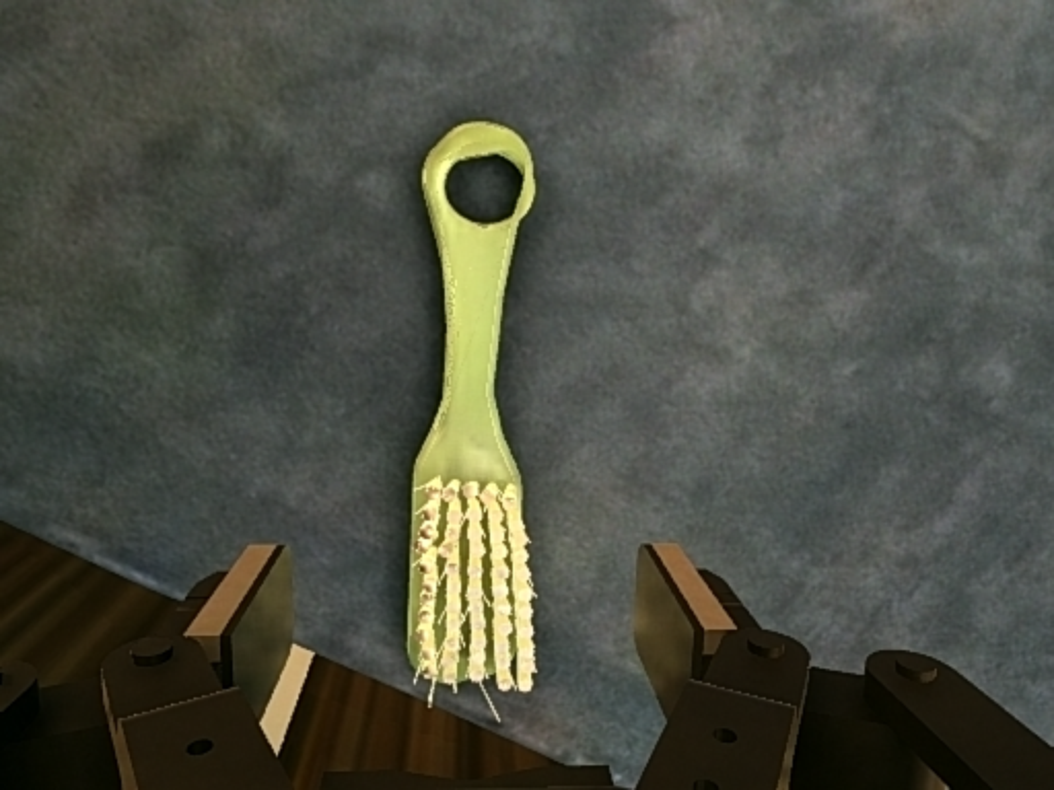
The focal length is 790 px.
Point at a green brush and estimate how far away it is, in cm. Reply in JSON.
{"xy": [484, 523], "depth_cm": 22.8}
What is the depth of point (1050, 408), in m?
0.241
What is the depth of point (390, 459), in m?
0.229
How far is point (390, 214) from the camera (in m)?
0.216
